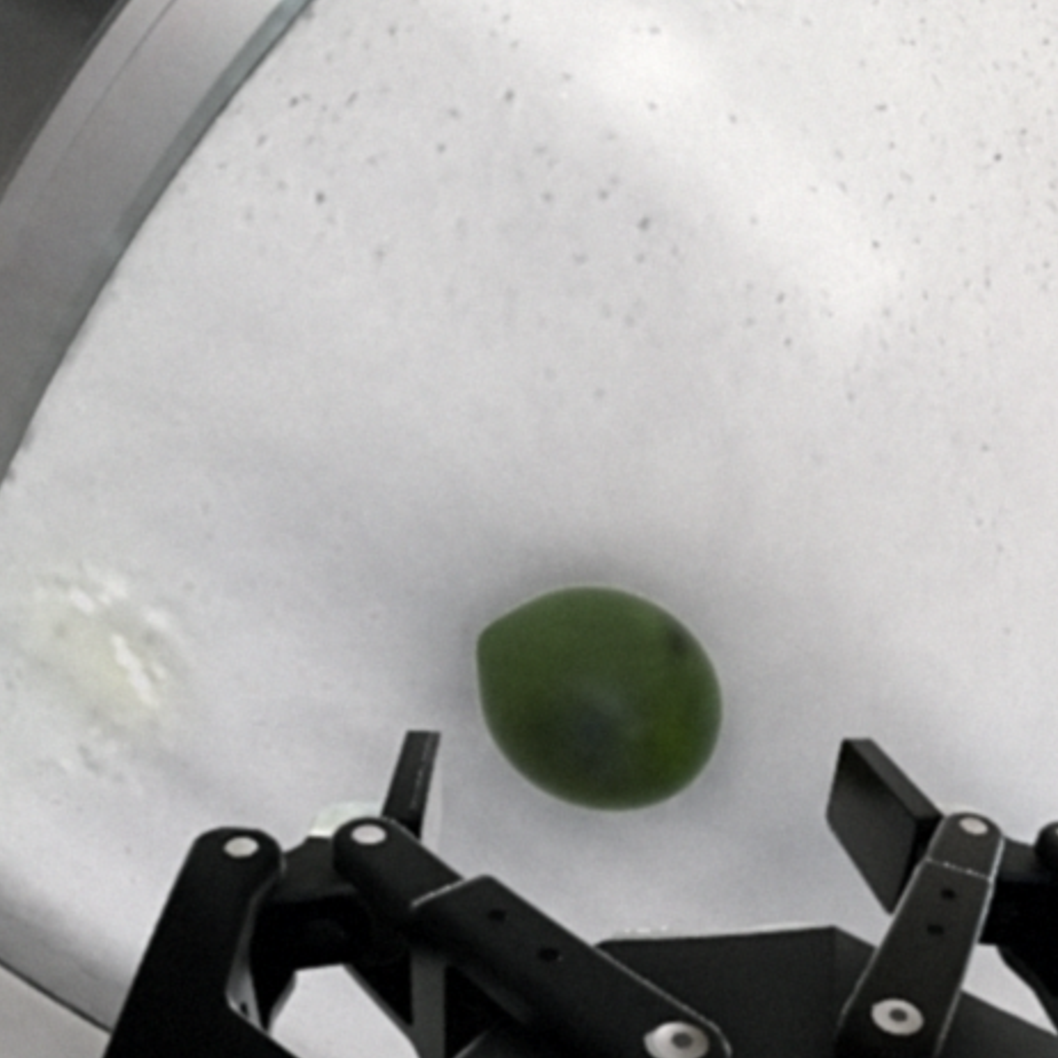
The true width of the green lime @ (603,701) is 6 cm.
